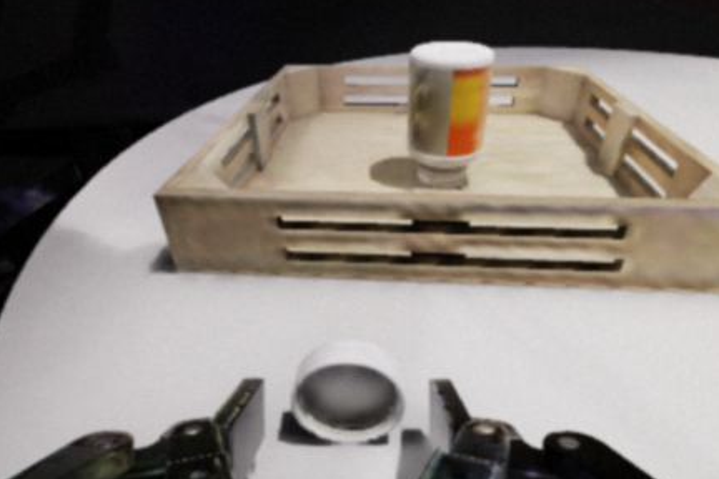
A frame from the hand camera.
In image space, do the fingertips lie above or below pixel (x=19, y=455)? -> above
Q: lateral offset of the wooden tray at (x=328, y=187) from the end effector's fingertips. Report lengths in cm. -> left: 2.2 centimeters
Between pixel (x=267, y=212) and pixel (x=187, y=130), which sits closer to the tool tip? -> pixel (x=267, y=212)
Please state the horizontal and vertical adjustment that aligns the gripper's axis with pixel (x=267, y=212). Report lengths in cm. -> left: 4.4 centimeters, then up: 7.0 centimeters
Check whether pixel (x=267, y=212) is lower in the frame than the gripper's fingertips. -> nope
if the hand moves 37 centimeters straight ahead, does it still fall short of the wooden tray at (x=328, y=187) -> nope
